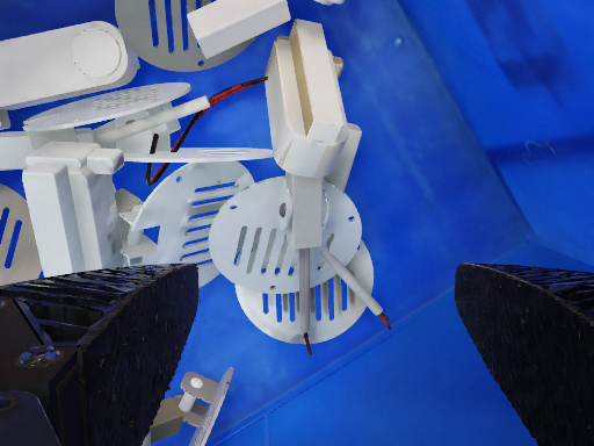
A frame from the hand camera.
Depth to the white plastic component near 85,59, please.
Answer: approximately 26.0 centimeters
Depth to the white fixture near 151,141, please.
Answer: approximately 26.1 centimeters
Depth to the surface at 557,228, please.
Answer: approximately 27.8 centimeters
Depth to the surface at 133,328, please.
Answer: approximately 9.7 centimeters
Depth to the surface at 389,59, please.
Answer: approximately 29.9 centimeters
